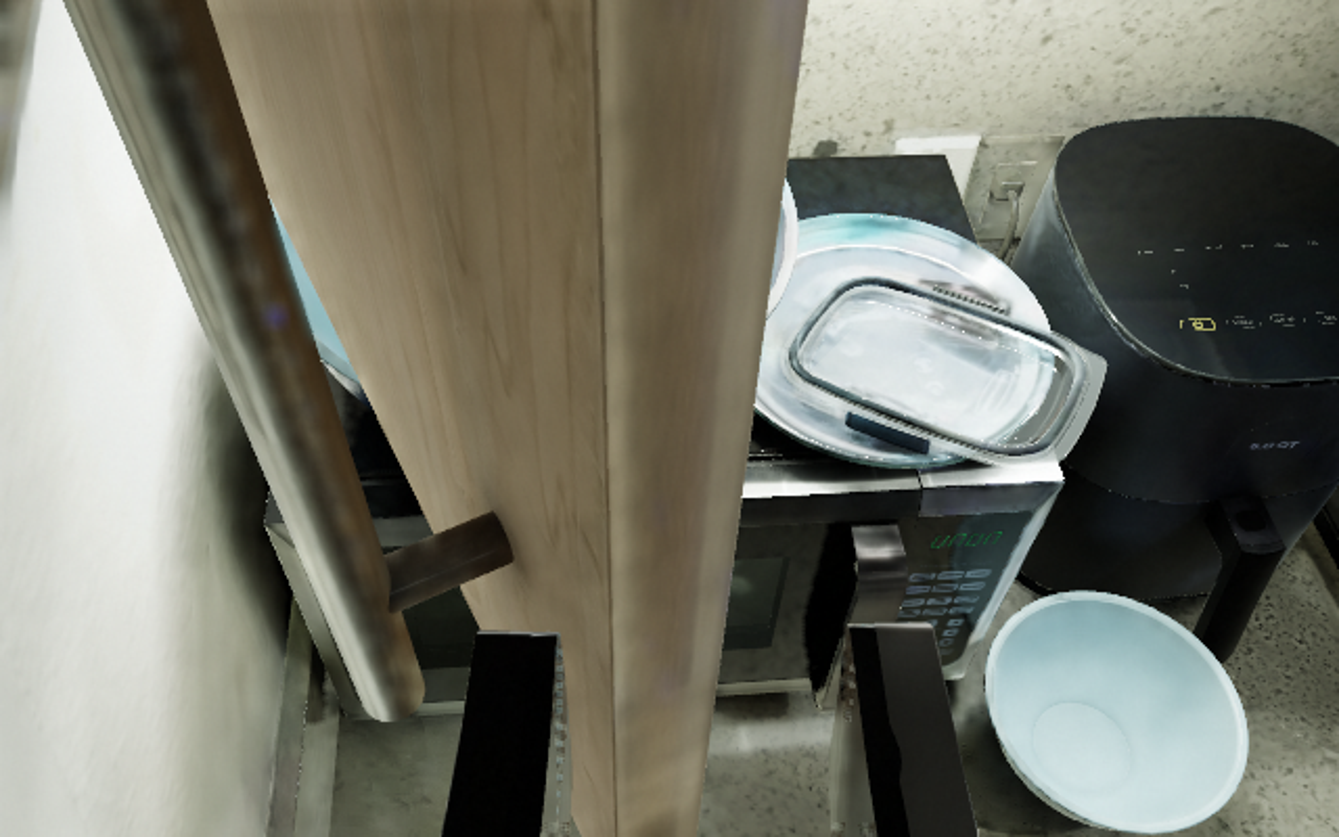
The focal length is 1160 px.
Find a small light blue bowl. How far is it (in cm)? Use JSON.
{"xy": [1076, 702], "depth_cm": 91.4}
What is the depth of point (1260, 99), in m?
0.942
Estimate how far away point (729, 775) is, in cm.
87.1
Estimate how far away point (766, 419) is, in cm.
70.7
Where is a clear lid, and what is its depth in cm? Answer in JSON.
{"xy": [890, 375], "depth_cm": 74.0}
